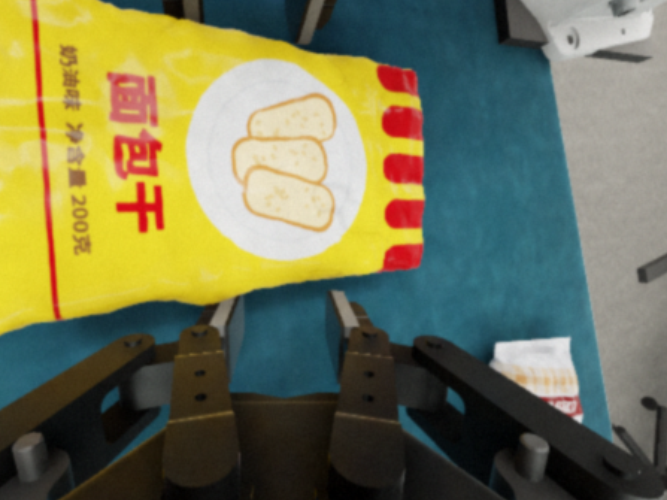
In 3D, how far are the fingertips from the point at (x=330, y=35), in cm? The gap is 16.5 cm.
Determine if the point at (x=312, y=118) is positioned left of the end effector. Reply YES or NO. NO
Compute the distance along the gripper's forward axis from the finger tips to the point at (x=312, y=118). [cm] 1.0 cm along the approach axis.
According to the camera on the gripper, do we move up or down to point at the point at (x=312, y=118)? The answer is up.
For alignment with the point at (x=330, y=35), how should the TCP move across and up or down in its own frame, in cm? The gripper should go 2.7 cm right and 13.3 cm up.
